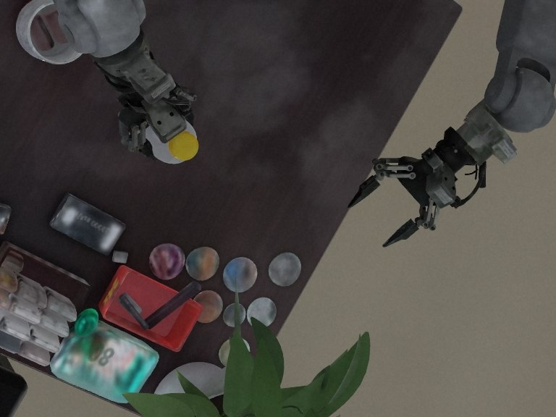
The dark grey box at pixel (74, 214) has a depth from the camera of 1.75 m.
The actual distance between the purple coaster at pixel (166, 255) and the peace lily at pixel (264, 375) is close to 0.40 m.
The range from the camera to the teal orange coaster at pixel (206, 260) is 1.88 m.
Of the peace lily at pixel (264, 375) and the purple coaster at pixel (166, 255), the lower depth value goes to the peace lily.
